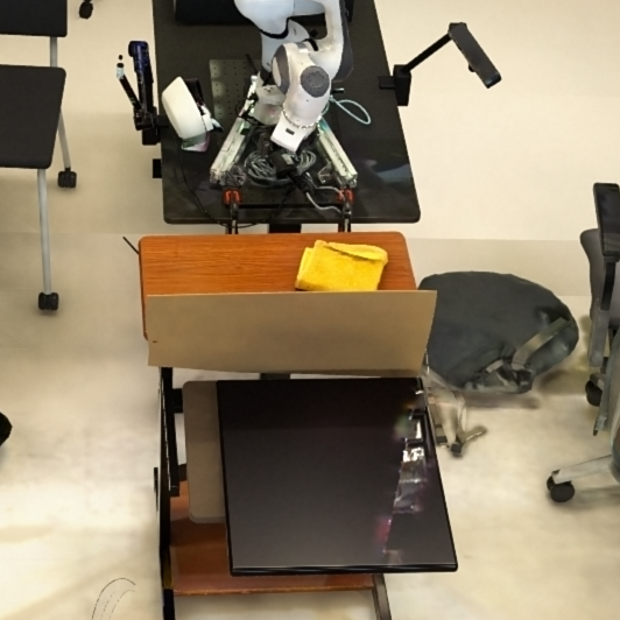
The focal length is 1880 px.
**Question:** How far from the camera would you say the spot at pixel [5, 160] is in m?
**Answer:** 4.88

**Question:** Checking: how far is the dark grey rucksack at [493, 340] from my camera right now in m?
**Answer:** 4.95

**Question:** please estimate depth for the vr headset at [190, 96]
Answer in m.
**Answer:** 4.42

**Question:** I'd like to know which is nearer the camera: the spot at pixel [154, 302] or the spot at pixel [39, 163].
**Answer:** spot at pixel [154, 302]

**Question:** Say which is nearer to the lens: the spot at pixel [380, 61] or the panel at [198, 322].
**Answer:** panel at [198, 322]

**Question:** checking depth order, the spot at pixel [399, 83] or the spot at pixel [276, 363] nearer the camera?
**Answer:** spot at pixel [276, 363]

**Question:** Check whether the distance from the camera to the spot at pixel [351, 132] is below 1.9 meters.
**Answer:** No.

